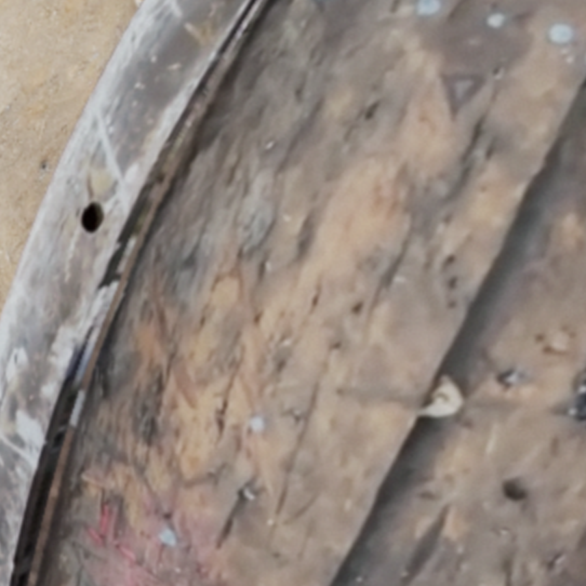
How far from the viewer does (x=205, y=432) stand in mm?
126

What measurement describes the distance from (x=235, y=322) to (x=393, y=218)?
0.130 ft

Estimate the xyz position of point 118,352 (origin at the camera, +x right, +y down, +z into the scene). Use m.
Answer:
(-0.042, 0.013, 0.136)

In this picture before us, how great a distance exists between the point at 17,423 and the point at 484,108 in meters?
0.13

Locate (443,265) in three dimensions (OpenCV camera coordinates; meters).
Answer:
(0.030, -0.006, 0.114)

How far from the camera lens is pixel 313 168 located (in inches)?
4.84

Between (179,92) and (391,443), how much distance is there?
9.3 cm

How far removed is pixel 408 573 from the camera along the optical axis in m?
0.11

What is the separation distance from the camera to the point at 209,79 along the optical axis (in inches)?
5.16

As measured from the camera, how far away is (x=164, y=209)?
0.13 m

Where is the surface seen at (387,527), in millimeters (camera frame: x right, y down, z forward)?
(19, 49, 114)

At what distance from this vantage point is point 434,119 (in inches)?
4.57

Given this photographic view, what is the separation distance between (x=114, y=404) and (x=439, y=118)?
0.10 metres

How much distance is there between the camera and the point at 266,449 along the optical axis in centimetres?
12.2

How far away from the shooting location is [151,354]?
13.2 cm

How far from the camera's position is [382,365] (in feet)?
0.38

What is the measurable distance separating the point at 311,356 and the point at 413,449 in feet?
0.09
